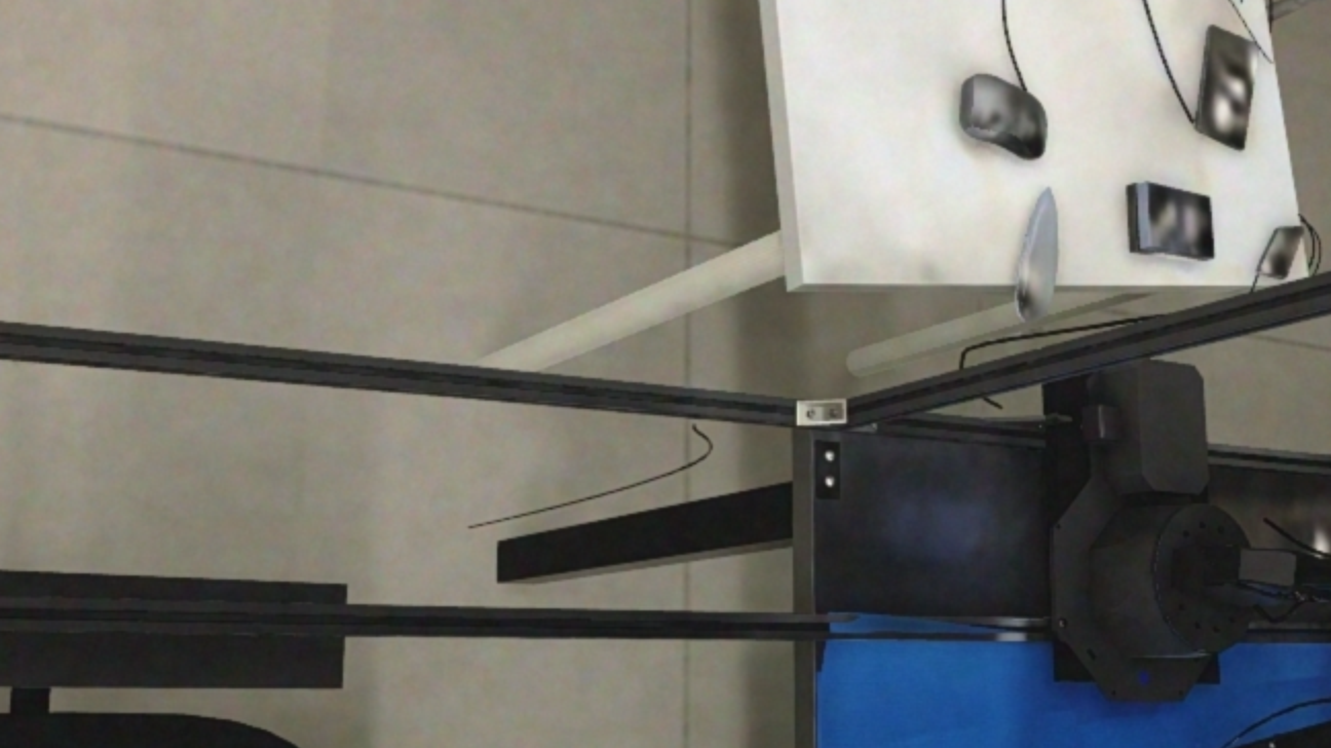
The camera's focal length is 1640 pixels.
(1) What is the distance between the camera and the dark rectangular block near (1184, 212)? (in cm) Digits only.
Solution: 159
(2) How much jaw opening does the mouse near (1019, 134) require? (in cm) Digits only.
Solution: 6
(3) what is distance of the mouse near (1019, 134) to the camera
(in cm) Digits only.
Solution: 148
